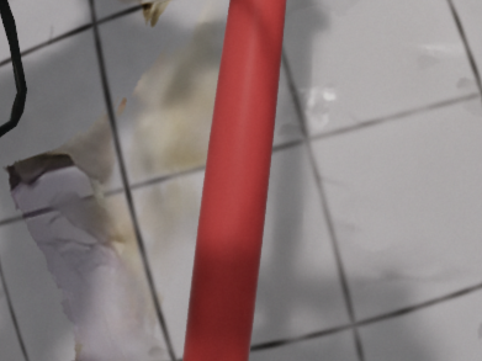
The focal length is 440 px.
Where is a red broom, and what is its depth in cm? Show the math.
Position in the image: (229, 133)
Opposite edges: (203, 183), (267, 191)
Span in pixels = √((267 - 203)² + (191 - 183)²) = 64 px
Actual span ≈ 2.2 cm
Distance = focal length × actual span / span in pixels = 440 × 2.2 / 64 = 15.1 cm
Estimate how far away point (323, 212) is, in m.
0.33
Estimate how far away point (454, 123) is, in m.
0.32
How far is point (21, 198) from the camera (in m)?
0.36
